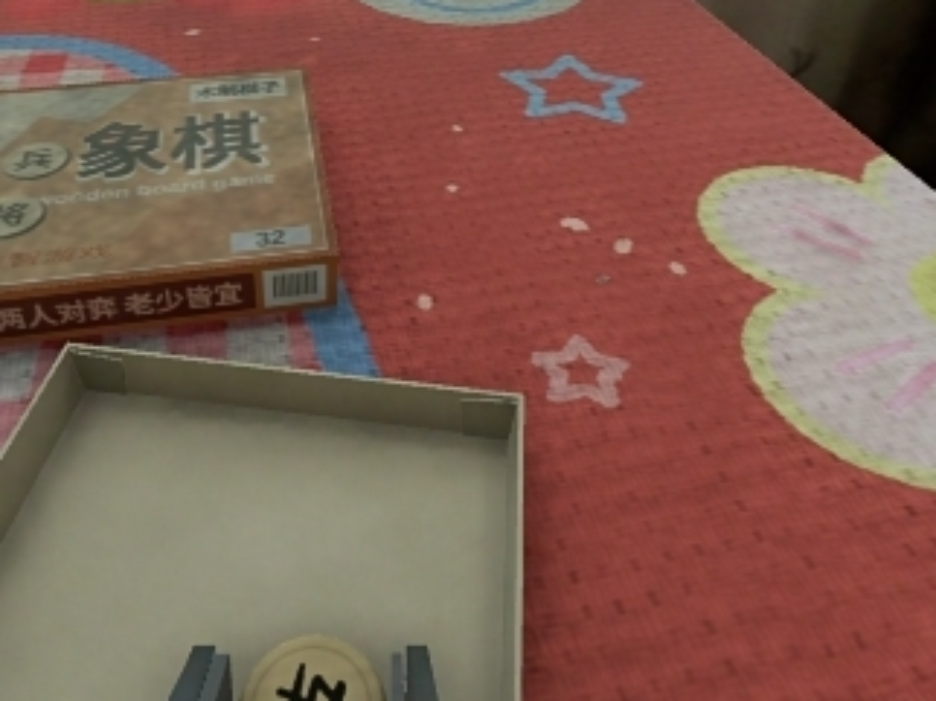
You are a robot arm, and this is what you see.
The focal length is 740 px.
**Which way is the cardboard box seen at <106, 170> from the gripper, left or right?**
Left.

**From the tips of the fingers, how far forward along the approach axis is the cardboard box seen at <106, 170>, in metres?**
Close to 0.140m.

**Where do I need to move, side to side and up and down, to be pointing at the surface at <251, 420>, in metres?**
Translate 0.021m to the left and 0.028m up.

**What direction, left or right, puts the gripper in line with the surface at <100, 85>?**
The surface at <100, 85>? left.

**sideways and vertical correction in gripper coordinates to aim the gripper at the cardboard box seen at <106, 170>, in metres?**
Shift 0.080m to the left and 0.092m up.

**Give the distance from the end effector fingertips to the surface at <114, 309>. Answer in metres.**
0.127m.

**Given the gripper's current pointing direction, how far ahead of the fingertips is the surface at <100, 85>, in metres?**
Approximately 0.191m.

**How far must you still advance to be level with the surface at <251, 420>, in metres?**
0.068m more.

